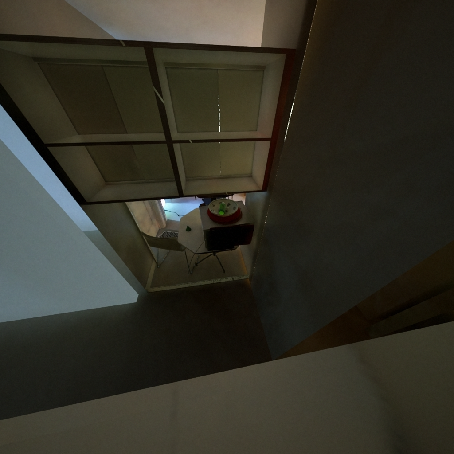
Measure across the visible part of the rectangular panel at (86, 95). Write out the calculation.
Real size ≈ 35.5 cm
Edges: (63, 109), (109, 83)
Size in the image = √((109 - 63)² + (109 - 83)²) = 53 px
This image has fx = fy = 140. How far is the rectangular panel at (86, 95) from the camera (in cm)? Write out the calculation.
Depth = focal length · real size / size in the image = 140 · 35.5 / 53 = 93.8 cm
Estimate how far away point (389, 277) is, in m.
0.425
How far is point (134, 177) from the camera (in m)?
1.279
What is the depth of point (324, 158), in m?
0.610
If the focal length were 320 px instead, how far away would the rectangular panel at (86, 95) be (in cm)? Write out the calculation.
Depth = focal length · real size / size in the image = 320 · 35.5 / 53 = 214.3 cm
